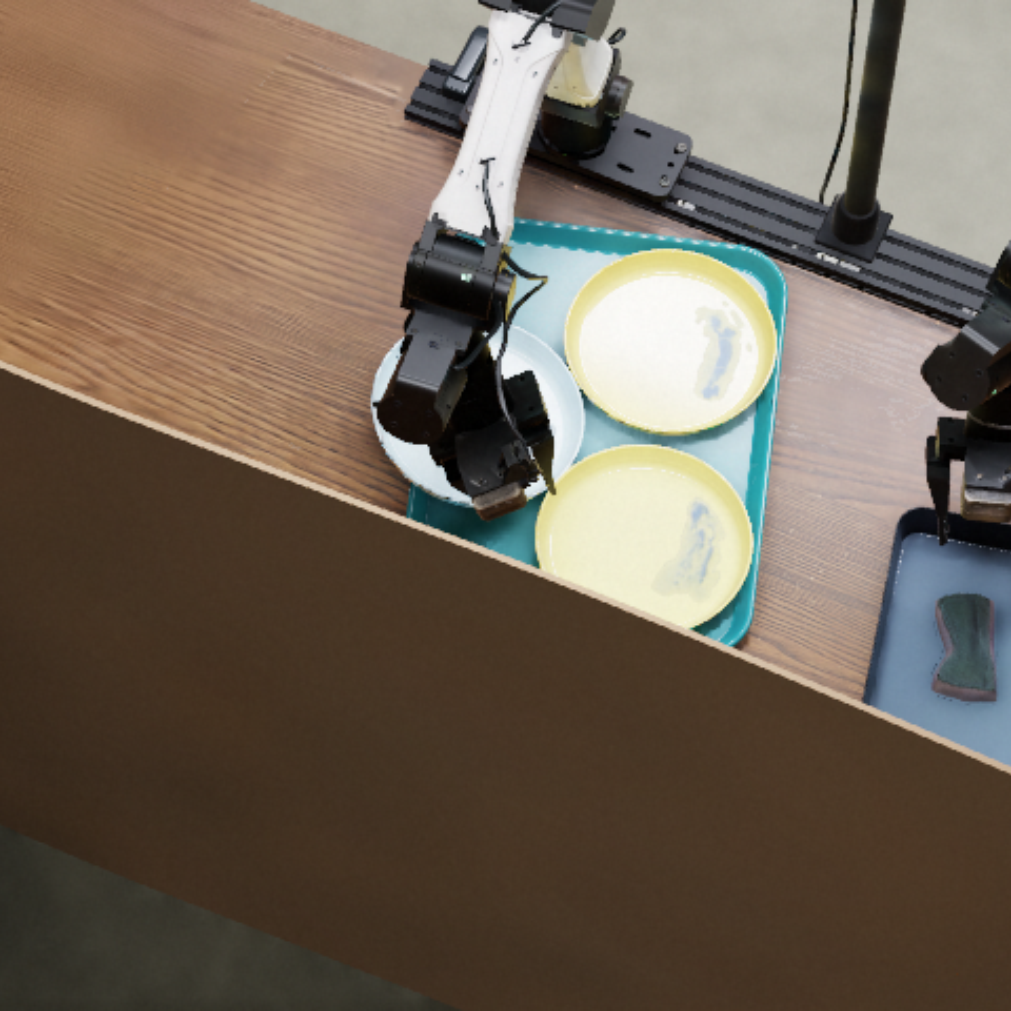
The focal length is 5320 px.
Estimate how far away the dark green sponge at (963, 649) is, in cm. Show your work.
Actual span ≈ 9.4 cm
Edges: (963, 593), (963, 701)
Apparent span = 701 - 593 = 108 px
Depth = focal length × actual span / apparent span = 5320 × 9.4 / 108 = 463.0 cm
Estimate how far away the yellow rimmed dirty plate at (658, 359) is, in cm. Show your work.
Actual span ≈ 18.0 cm
Edges: (598, 269), (741, 412)
Apparent span = √((741 - 598)² + (412 - 269)²) = 202 px
Depth = focal length × actual span / apparent span = 5320 × 18.0 / 202 = 474.1 cm
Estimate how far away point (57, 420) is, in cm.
375.7
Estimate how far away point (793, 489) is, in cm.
455.3
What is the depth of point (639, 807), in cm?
390.7
